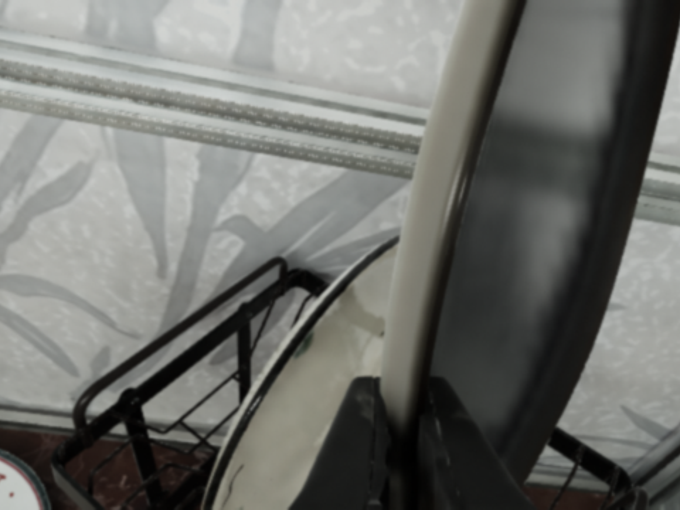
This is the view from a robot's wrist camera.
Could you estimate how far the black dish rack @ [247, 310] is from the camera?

I'd say 0.398 m.

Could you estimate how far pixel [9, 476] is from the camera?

I'd say 0.508 m.

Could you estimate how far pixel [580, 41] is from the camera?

I'd say 0.122 m.

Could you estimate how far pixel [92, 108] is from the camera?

I'd say 0.300 m.

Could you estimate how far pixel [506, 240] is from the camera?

I'd say 0.119 m.

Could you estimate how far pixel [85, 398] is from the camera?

I'd say 0.299 m.

